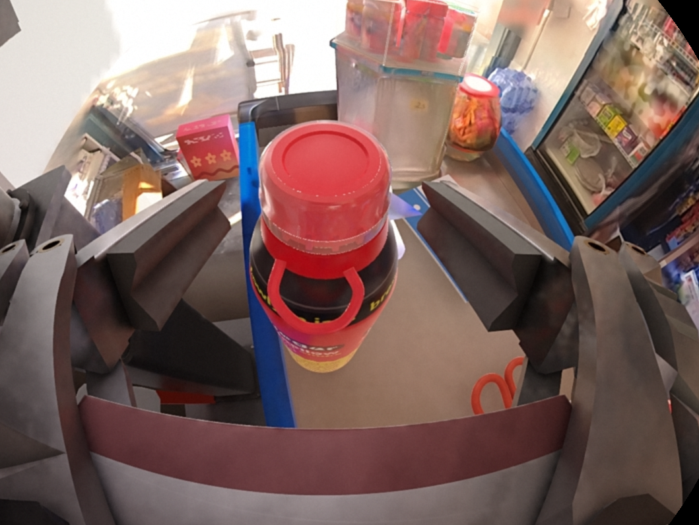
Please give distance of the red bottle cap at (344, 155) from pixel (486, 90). Close to 49.6 cm.
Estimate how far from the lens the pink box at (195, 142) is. Close to 118.0 cm.
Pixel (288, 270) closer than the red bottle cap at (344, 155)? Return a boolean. False
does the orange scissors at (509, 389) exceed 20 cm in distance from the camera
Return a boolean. True
